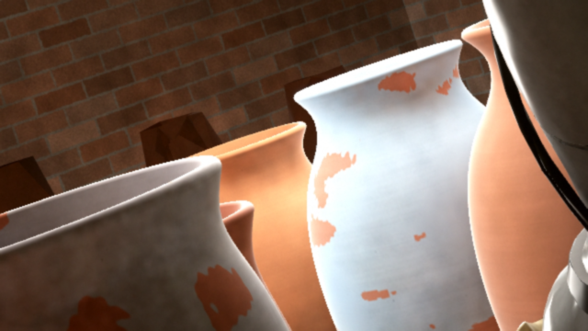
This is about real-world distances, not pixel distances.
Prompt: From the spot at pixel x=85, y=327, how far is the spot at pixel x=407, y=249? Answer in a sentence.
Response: I'd say 164 centimeters.

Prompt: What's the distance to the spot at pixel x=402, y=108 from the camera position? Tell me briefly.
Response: Maybe 266 centimeters.

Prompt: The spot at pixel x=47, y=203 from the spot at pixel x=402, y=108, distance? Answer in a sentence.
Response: I get 143 centimeters.

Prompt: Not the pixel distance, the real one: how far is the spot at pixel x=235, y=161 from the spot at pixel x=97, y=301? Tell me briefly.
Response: Best guess: 199 centimeters.

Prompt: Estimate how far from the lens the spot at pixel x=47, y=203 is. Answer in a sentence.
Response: It's 130 centimeters away.

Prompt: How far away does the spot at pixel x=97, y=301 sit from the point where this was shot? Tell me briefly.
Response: Approximately 101 centimeters.

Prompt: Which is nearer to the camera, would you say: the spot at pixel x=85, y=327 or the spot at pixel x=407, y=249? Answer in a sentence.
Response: The spot at pixel x=85, y=327 is closer to the camera.

